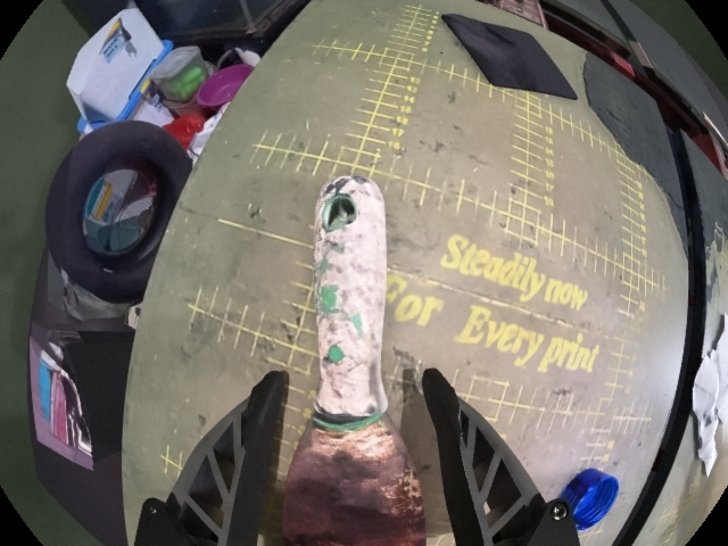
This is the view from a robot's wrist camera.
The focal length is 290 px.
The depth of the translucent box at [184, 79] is 76 cm.
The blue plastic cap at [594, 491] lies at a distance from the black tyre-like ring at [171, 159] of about 112 cm.
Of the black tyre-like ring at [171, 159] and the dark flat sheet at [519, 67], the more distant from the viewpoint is the black tyre-like ring.
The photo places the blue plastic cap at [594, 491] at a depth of 11 cm.
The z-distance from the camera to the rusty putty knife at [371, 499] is 11 cm.
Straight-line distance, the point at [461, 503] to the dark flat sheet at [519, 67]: 27 cm.
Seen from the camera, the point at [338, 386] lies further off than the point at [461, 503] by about 5 cm.
